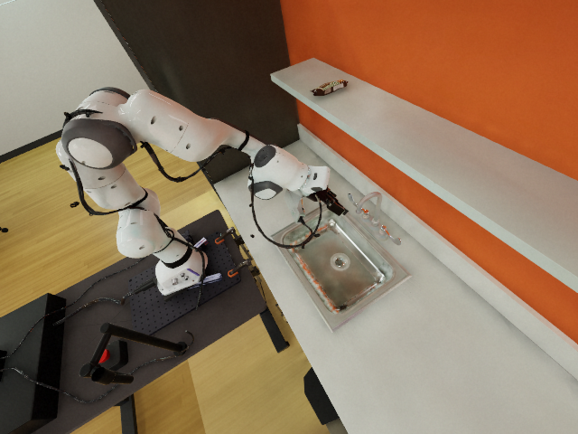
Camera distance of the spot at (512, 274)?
68 cm
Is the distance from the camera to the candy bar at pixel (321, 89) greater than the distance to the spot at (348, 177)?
no
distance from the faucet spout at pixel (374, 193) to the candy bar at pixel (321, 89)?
39 cm
